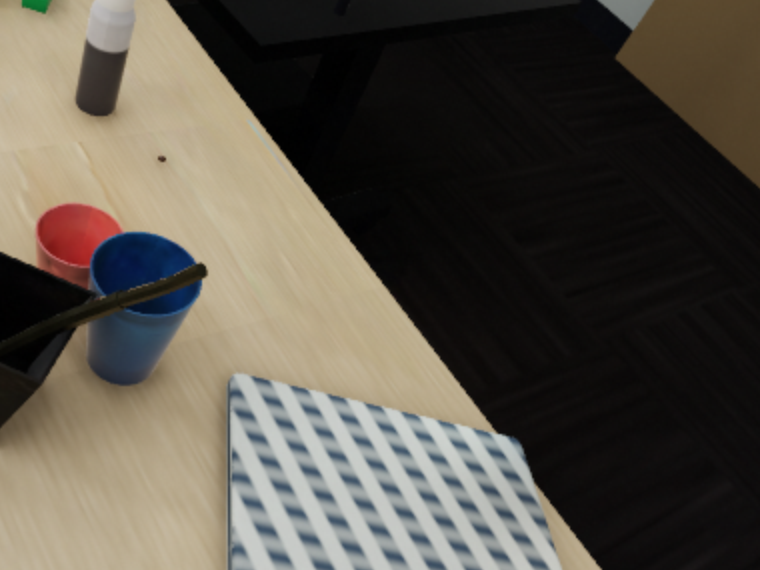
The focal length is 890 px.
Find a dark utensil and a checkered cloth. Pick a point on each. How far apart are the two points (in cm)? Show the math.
Dark utensil: pixel (147, 291), depth ≈ 59.8 cm
Checkered cloth: pixel (377, 539), depth ≈ 71.9 cm
Offset in the image plane ≈ 26.4 cm
Depth offset = 71.9 - 59.8 = 12.1 cm
Straight-line distance = √(offset in the image plane² + depth offset²) = √(26.4² + 12.1²) = 29.0 cm
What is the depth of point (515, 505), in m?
0.78
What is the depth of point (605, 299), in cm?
228.8
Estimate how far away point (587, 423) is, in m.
1.97
